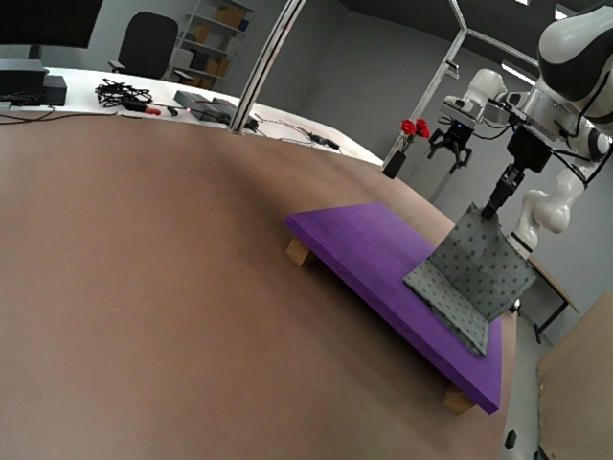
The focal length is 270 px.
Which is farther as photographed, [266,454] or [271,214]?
[271,214]

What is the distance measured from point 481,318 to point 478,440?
24.3cm

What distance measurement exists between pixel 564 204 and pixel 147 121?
1.355m

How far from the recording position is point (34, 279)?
0.665 feet

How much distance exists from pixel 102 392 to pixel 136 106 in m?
0.854

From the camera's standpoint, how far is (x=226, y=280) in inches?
14.72

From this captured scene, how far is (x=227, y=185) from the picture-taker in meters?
0.599

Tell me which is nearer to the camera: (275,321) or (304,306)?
(275,321)

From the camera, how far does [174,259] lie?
35.5 centimetres

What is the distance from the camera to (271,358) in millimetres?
303

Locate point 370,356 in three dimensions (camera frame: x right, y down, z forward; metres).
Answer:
(0.096, 0.191, 0.374)

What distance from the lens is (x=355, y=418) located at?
0.276m

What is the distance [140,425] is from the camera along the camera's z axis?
16.8 centimetres

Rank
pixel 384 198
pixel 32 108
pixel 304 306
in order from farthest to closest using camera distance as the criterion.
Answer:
pixel 384 198 > pixel 32 108 > pixel 304 306

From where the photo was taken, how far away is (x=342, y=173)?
3.755 feet

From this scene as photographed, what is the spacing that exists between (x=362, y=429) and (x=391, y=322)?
15.8 centimetres

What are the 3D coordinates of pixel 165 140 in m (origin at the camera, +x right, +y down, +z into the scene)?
(-0.379, -0.240, 0.641)

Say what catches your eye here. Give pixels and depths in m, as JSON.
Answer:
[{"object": "board", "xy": [346, 241], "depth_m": 0.470}, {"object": "dark vase", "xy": [394, 166], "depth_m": 1.585}]
